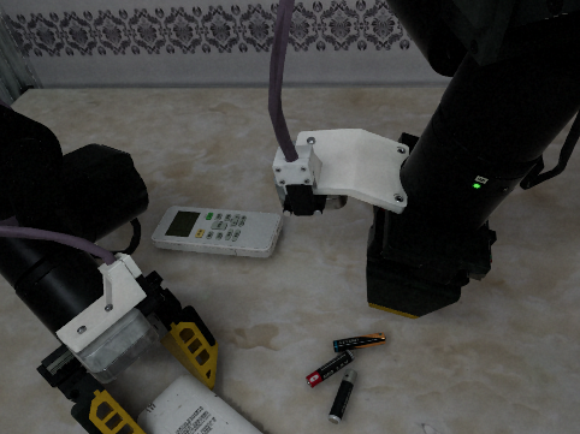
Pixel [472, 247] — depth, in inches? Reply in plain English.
That's 11.1 inches.
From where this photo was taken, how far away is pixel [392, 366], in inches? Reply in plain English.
The camera is 15.9 inches from pixel [392, 366].
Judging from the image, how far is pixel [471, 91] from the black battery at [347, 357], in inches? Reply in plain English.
9.7 inches or so.
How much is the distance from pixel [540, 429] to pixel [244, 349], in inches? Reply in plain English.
Around 9.2 inches, point to point.
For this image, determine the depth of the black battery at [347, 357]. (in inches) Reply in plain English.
The black battery at [347, 357] sits about 16.0 inches away.
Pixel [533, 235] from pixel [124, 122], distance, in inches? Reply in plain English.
It comes to 22.0 inches.
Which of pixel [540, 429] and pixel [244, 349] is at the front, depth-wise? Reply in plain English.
Pretty sure it's pixel [540, 429].
